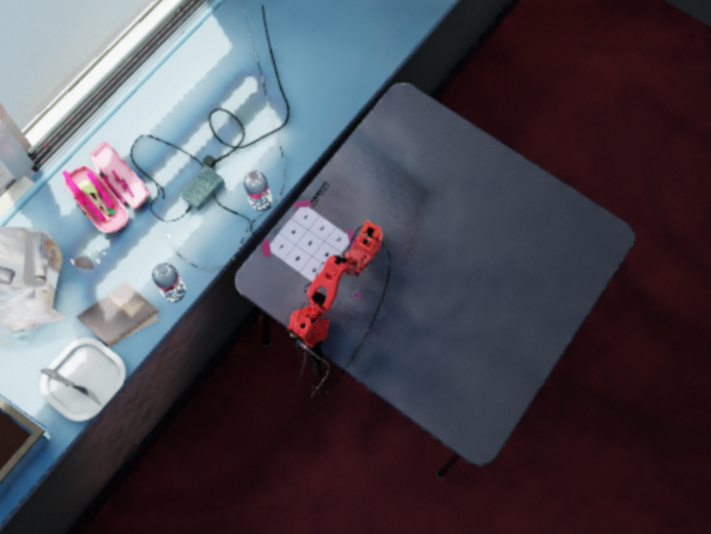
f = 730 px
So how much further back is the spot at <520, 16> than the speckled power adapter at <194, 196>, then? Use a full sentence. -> Measured from the camera, the spot at <520, 16> sits behind the speckled power adapter at <194, 196> by 3.8 feet.
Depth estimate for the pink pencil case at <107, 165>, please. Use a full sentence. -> From the lens, the pink pencil case at <107, 165> is about 7.1 feet away.
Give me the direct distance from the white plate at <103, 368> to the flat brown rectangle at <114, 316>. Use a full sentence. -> A straight line from the white plate at <103, 368> to the flat brown rectangle at <114, 316> would be 0.5 feet long.
